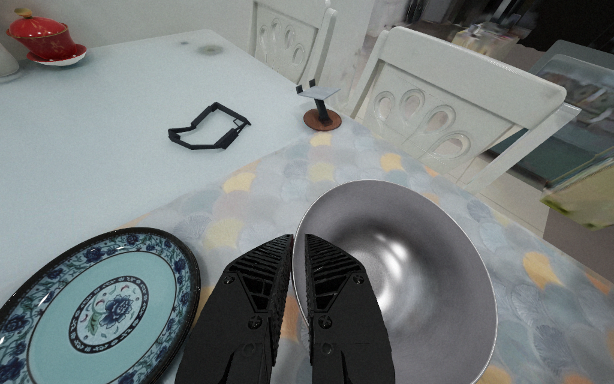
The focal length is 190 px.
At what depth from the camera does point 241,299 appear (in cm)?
7.1

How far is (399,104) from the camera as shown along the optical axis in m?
0.457

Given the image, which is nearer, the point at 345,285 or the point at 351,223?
the point at 345,285

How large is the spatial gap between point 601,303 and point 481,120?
0.320 meters

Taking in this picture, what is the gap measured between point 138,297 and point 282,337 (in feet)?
0.549

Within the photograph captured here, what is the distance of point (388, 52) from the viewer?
1.403ft

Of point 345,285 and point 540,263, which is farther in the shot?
point 540,263

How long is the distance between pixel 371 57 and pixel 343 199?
0.464m

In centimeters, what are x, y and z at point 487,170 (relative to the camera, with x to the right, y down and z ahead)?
(35.4, -4.2, 36.8)

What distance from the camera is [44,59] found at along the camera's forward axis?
487 mm

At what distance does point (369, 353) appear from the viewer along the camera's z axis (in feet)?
0.177

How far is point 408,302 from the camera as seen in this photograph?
147mm

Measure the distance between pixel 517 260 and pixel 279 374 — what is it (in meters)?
0.376

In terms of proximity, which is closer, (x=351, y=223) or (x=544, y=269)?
(x=351, y=223)

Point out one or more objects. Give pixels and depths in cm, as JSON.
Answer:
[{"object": "phone stand", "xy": [331, 122], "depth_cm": 43.3}, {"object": "white chair", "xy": [502, 97], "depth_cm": 33.1}, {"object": "red container", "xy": [31, 26], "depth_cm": 42.6}, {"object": "red tea cup", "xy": [48, 45], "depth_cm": 44.9}]

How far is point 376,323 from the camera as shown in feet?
0.204

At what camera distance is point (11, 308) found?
0.611 feet

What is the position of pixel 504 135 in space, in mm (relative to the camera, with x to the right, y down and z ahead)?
(366, -105, 349)
